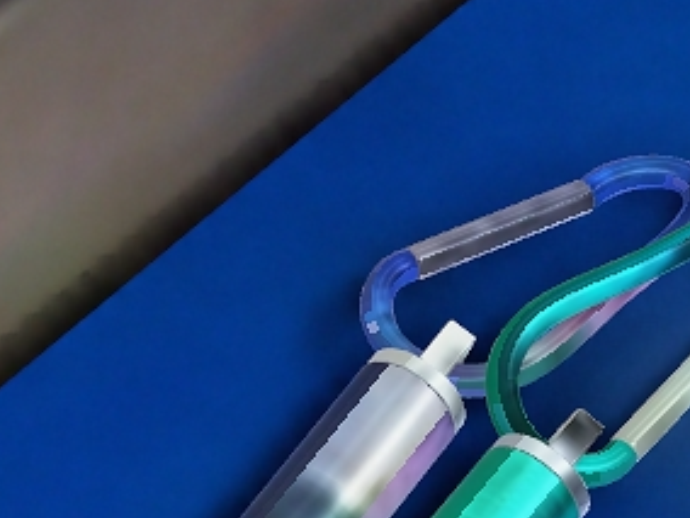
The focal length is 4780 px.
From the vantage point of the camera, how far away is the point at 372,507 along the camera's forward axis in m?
0.52

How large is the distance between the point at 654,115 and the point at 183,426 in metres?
0.07

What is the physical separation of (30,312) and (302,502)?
65 mm

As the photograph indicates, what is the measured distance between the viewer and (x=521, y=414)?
530 millimetres

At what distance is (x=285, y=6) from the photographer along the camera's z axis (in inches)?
22.44

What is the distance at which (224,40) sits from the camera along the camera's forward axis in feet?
1.85

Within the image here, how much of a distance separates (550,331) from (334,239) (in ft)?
0.10

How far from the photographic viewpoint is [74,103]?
1.792 ft

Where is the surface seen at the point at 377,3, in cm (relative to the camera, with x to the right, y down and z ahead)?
(0.4, -3.1, 58.8)

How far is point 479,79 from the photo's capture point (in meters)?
0.57

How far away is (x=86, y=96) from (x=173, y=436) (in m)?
0.04

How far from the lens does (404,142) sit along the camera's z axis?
0.56m

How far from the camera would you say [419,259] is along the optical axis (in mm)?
543

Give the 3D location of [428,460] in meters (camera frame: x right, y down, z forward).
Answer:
(0.009, 0.022, 0.528)

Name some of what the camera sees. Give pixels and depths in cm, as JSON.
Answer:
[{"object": "blue carabiner", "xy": [581, 195], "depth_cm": 55.1}, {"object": "green carabiner", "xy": [632, 266], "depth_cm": 54.2}, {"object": "dark grey mini flashlight", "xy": [346, 504], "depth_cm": 51.9}, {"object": "green mini flashlight", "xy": [506, 502], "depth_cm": 51.8}]
